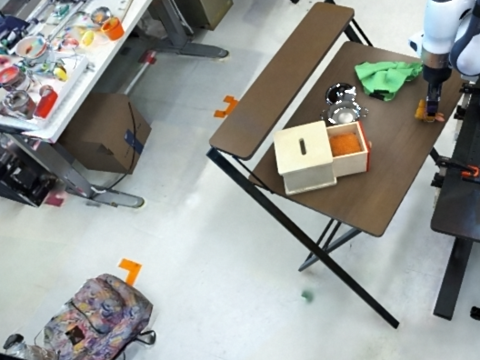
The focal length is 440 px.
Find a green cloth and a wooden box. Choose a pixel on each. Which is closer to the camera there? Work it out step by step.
Green cloth: pixel (388, 75), depth ~ 133.9 cm
Wooden box: pixel (305, 156), depth ~ 118.4 cm
Compare the depths: 118.4 < 133.9
Closer to the camera: wooden box
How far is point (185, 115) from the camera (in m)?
2.509
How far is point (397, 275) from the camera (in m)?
1.852
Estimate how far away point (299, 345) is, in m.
1.806
